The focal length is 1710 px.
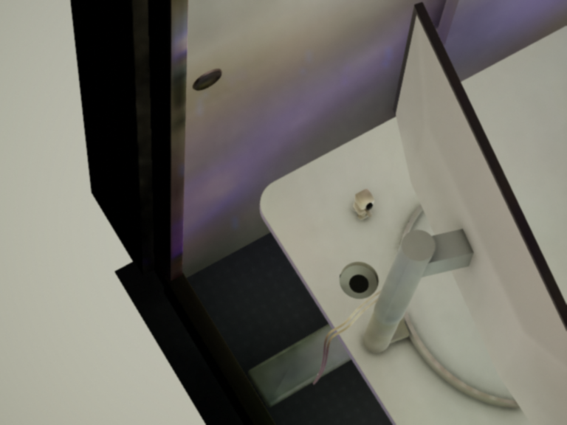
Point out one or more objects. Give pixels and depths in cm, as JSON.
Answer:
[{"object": "desk toy", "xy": [365, 206], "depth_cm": 281.4}, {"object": "monitor", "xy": [509, 276], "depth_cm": 233.5}]

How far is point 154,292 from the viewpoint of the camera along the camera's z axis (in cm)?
377.4

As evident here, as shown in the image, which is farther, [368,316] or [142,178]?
[142,178]

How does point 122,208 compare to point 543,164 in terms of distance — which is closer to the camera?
point 543,164

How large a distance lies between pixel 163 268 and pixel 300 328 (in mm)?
338

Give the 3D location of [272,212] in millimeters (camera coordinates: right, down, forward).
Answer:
(-18, 1, 2865)

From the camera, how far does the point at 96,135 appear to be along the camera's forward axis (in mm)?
3462

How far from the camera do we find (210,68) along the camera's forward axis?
2.88 m

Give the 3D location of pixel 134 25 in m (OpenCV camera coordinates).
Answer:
(-0.235, -0.296, 2.701)

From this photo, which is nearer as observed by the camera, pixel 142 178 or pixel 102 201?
pixel 142 178

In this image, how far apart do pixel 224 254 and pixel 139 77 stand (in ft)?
3.20

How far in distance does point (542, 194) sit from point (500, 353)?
49.8 centimetres

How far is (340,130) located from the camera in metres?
3.52

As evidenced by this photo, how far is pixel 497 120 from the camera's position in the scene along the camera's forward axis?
9.695 feet

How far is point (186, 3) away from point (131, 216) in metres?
1.07

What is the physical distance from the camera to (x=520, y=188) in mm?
2910

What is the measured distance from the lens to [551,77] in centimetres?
299.3

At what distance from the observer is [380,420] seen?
12.132 feet
